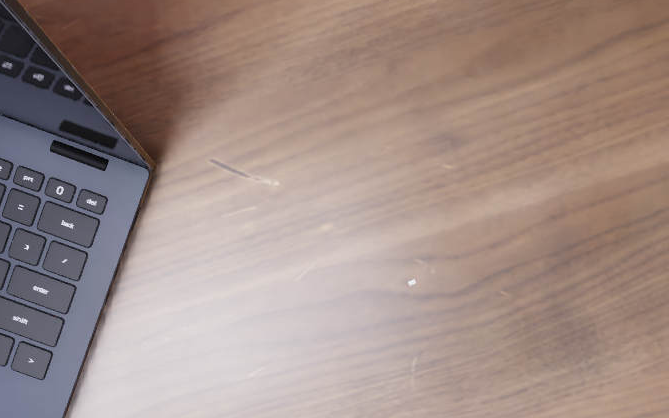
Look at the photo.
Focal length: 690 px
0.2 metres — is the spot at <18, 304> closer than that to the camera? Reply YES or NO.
NO
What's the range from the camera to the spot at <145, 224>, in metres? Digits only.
0.367
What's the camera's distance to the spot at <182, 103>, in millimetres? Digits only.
366
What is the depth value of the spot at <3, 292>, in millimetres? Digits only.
358
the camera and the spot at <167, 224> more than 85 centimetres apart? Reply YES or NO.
NO
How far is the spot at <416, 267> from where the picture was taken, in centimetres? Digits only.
36.7
